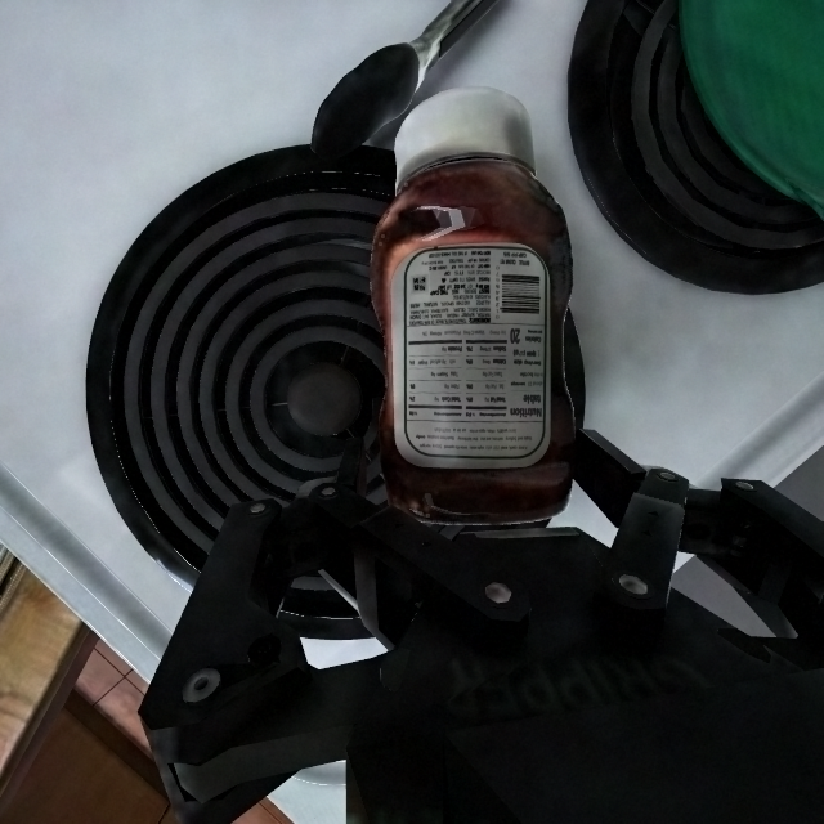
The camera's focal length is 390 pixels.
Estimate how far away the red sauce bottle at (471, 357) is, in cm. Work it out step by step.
True size ≈ 12.1 cm
Opposite edges: (469, 157), (474, 525)
Size in the image = √((474 − 469)² + (525 − 157)²) = 368 px
Depth = focal length × true size ÷ size in the image = 390 × 12.1 ÷ 368 = 12.8 cm
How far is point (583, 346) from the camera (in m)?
0.195
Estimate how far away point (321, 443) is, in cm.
22.7
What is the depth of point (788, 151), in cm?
17.4
